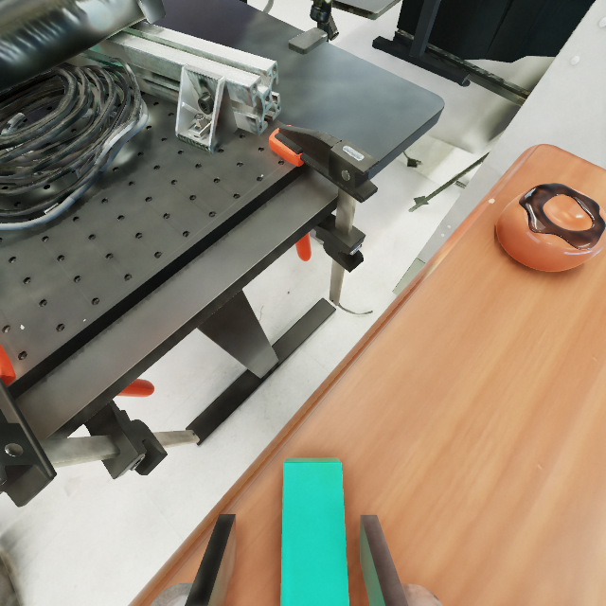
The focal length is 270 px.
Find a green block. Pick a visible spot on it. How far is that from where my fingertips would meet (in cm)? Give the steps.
Where the fingertips would meet: at (298, 526), depth ≈ 11.9 cm
Green block: at (311, 571), depth ≈ 11.2 cm
Forward = object depth - fingertip depth = 11.2 - 11.9 = -0.7 cm
Right of the fingertips ≈ 0.6 cm
Down from the fingertips ≈ 1.3 cm
Straight-line distance = √(forward² + right² + down²) = √((-0.7)² + 0.6² + 1.3²) = 1.6 cm
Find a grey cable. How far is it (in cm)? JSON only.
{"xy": [84, 188], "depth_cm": 21.2}
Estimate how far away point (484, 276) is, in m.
0.182
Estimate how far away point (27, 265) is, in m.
0.193
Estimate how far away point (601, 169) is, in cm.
22.1
